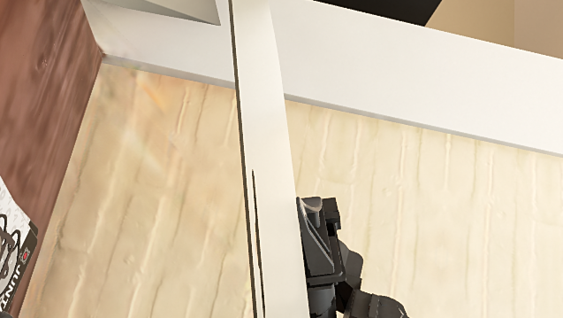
Pick the farther one: the flat white panel at column 262, row 183 or the spot at column 402, row 314. Answer: the spot at column 402, row 314
depth of the spot at column 41, row 191
Round it. Spell it out. Answer: eighty-three centimetres
Give the 3D distance separating the flat white panel at column 262, row 183 and the spot at column 347, row 267. Round it. Spell it out. Answer: forty-six centimetres
I need to know which of the spot at column 270, row 147 and the spot at column 240, row 79 is farther from the camera. Answer: the spot at column 270, row 147
Which is the more distant of the spot at column 284, row 228 and the spot at column 347, row 267? Answer: the spot at column 347, row 267
The spot at column 252, row 243 is how far from the camera? Round it. Spell it out. Answer: twelve centimetres
